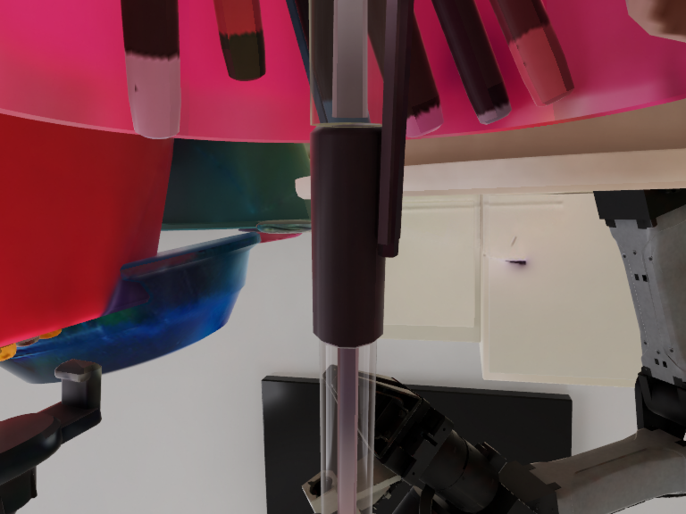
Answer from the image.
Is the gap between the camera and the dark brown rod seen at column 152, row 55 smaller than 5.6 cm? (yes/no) no
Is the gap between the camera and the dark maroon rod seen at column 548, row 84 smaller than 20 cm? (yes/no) yes
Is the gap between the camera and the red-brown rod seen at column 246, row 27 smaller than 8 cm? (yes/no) no
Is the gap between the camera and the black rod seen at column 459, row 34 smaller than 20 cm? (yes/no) yes
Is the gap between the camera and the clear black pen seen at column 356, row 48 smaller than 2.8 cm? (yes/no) no
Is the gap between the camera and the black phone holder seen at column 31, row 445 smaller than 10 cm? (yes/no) no
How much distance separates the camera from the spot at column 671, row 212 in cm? about 50.3 cm
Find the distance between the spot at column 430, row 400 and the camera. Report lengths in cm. about 190.9 cm
